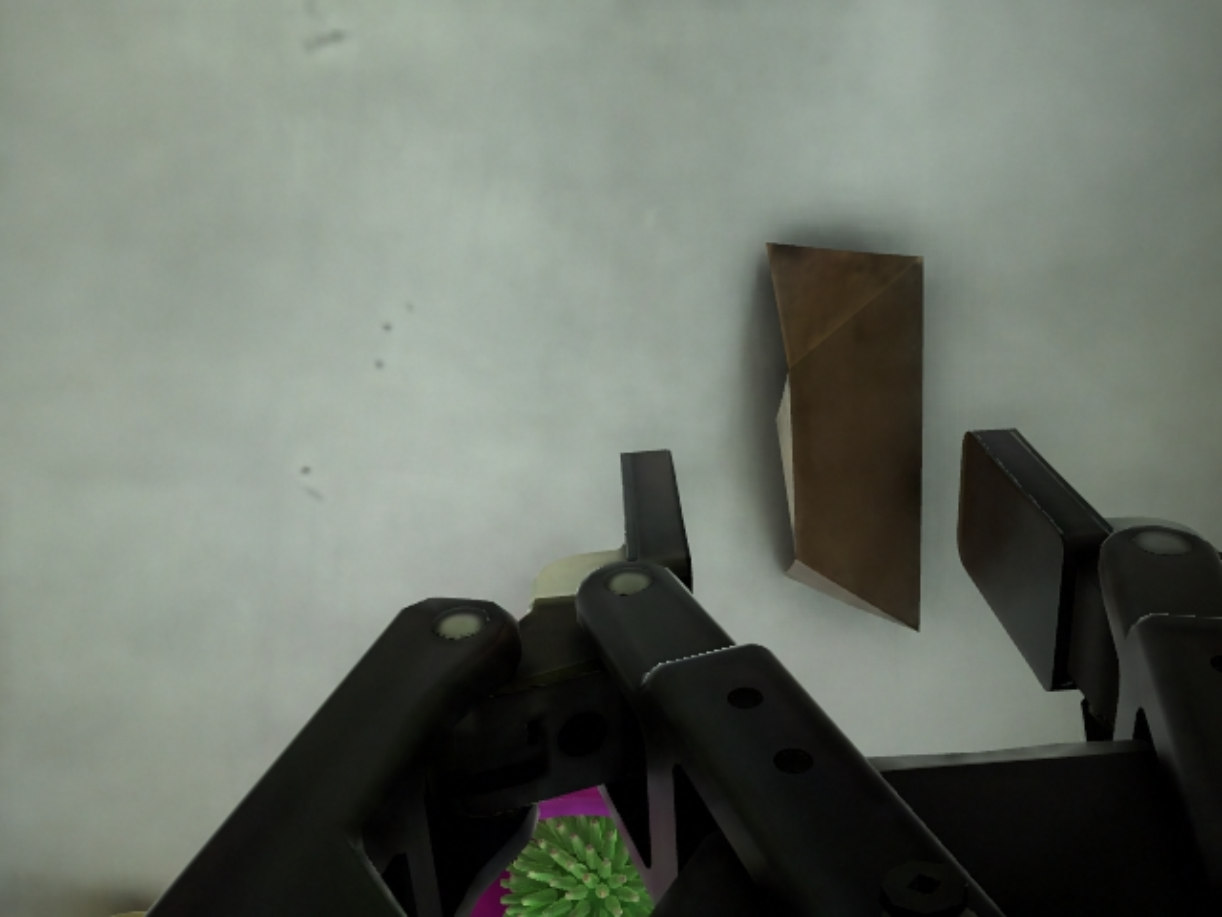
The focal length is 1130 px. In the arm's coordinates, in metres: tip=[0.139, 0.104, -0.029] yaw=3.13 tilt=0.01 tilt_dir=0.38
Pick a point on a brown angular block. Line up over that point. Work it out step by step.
Brown angular block: pixel (871, 554)
Spot straight below the gripper: (799, 467)
Error right in the picture ≈ 0.012 m
Error up in the picture ≈ -0.016 m
Picture right, in the arm's axes = (cos(yaw), sin(yaw)) = (cos(3.13), sin(3.13)) = (-1.000, 0.012)
Picture up, in the arm's axes = (-sin(yaw), cos(yaw)) = (-0.012, -1.000)
Move = error right × picture right + error up × picture up = 0.012 × (-1.000, 0.012) + (-0.016) × (-0.012, -1.000) = (-0.012, 0.016) m
New position = tip + move = (0.139, 0.104) + (-0.012, 0.016) = (0.127, 0.120) m
Length of the move = √((-0.012)² + 0.016²) = 0.02000 m
Lined up to begin with (within 0.02 m)? 0.02000 ≥ 0.02, so no
